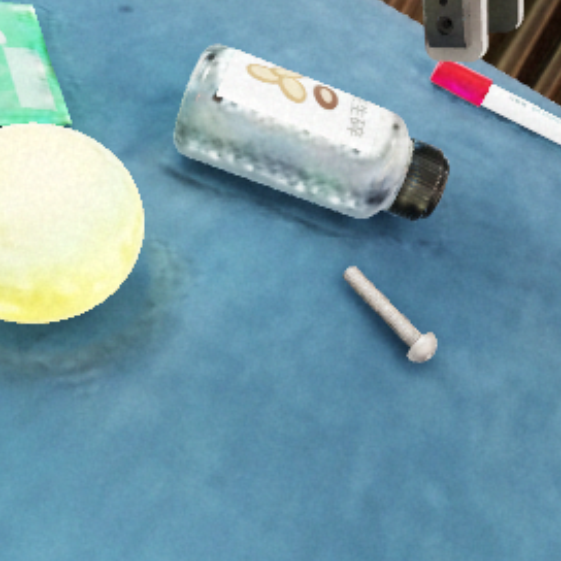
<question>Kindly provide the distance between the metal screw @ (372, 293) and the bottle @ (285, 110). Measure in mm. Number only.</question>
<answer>91</answer>
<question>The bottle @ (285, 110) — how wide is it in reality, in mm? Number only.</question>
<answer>55</answer>
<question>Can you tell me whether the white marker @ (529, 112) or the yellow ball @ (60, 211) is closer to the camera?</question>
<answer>yellow ball</answer>
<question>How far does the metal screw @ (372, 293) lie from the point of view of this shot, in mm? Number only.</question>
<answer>297</answer>
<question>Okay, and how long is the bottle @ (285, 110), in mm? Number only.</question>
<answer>108</answer>
